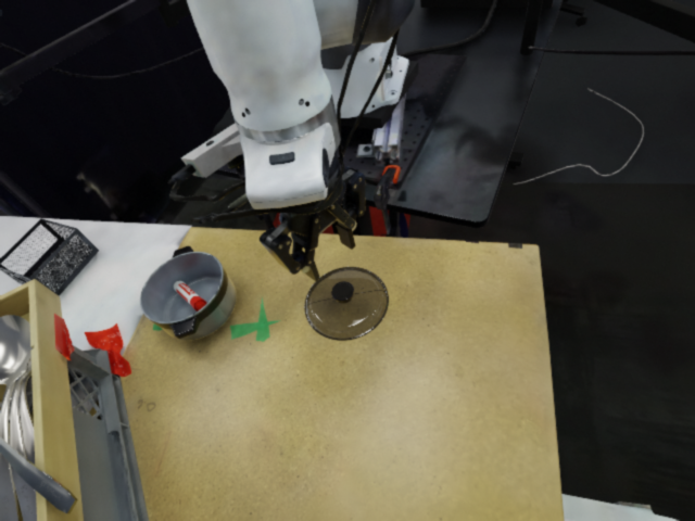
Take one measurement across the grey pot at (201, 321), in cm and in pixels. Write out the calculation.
Physical size ≈ 12.1 cm
Edge pixels: (159, 326), (221, 265)
Size in pixels = √((221 − 159)² + (326 − 265)²) = 87 px
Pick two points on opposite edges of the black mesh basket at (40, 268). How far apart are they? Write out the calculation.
Physical size ≈ 12.3 cm
Edge pixels: (23, 235), (73, 279)
Size in pixels = √((73 − 23)² + (279 − 235)²) = 67 px
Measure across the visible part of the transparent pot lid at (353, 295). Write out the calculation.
Physical size ≈ 11.9 cm
Edge pixels: (317, 333), (375, 274)
Size in pixels = √((375 − 317)² + (333 − 274)²) = 83 px
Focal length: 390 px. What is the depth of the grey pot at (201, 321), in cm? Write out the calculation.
Depth = focal length × physical size ÷ size in pixels = 390 × 12.1 ÷ 87 = 54.2 cm
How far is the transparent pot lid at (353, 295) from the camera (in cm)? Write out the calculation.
Depth = focal length × physical size ÷ size in pixels = 390 × 11.9 ÷ 83 = 55.9 cm
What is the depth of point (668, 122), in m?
1.724
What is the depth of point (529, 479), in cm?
40.4
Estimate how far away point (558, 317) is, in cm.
126.5
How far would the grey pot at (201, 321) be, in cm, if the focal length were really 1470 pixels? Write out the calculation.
Depth = focal length × physical size ÷ size in pixels = 1470 × 12.1 ÷ 87 = 204.4 cm
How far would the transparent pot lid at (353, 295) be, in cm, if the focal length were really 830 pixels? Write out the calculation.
Depth = focal length × physical size ÷ size in pixels = 830 × 11.9 ÷ 83 = 119.0 cm
